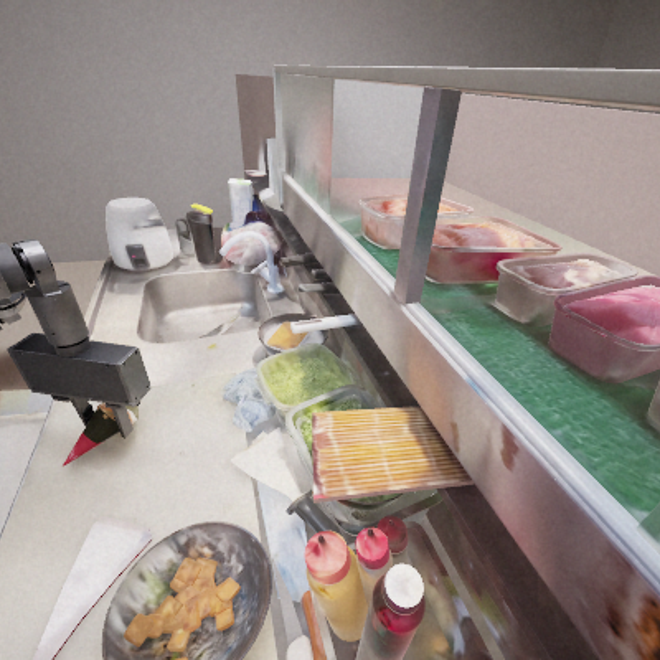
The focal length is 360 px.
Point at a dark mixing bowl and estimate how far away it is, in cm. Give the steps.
Position in the image: (142, 584)
Endpoints: (115, 590), (271, 590)
Size in the image = 271 - 115 = 156 px
True size ≈ 17.3 cm
Depth = focal length · true size / size in the image = 360 · 17.3 / 156 = 39.9 cm
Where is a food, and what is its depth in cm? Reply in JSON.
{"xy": [452, 240], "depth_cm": 52.9}
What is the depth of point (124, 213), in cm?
116.7
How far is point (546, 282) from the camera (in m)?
0.44
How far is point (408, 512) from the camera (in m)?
0.51
